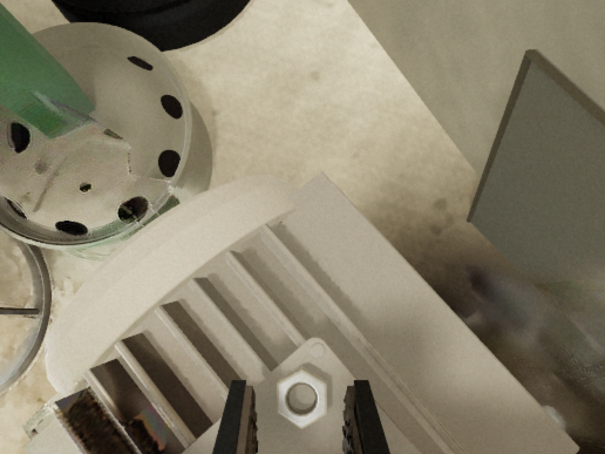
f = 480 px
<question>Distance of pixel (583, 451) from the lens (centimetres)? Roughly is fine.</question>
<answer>126 cm</answer>
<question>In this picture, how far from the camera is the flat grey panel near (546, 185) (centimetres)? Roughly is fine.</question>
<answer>96 cm</answer>
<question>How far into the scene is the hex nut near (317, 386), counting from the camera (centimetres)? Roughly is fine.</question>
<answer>15 cm</answer>
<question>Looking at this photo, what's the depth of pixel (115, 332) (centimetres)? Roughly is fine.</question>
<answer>18 cm</answer>
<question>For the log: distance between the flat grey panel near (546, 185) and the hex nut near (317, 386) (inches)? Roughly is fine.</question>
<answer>38 in</answer>
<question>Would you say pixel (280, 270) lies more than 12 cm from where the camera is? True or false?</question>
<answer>true</answer>
